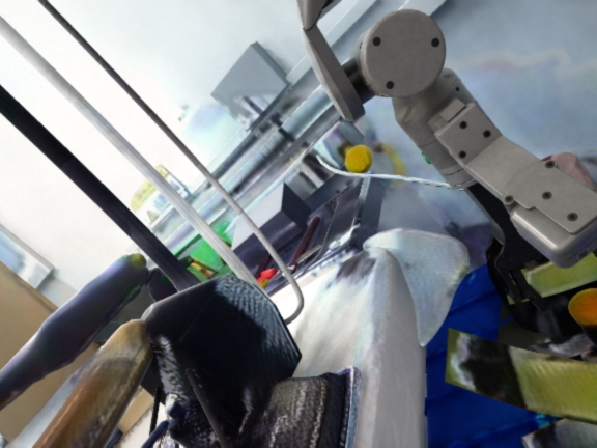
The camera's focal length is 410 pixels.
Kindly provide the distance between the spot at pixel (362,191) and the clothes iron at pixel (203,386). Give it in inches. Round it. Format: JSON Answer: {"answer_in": 14}
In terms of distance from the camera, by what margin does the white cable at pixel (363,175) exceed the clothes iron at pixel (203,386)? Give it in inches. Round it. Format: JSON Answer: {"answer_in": 13}
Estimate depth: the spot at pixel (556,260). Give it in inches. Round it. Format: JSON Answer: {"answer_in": 9}
